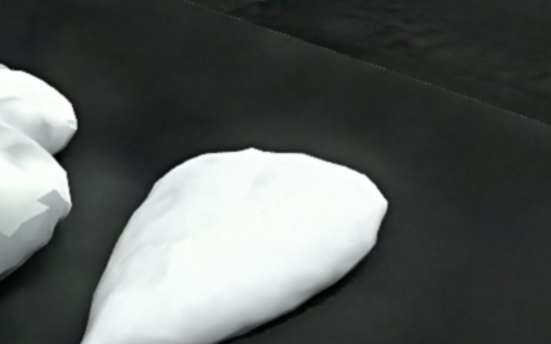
Q: How far is the spot at (272, 60) from me, looking through this camera? Roughly is fine.
A: Approximately 27 centimeters.
Q: Who's farther from the camera here, the spot at (97, 92) or the spot at (297, 249)?
A: The spot at (97, 92).
Q: The spot at (232, 291) vs the spot at (352, 141), which is nearer the lens?
A: The spot at (232, 291).
Q: For this image, determine the depth of the spot at (1, 46). Roughly is fine.
A: Approximately 27 centimeters.
Q: Is the separation between the spot at (204, 83) and the camera under 11 centimeters? True or false?
A: False.
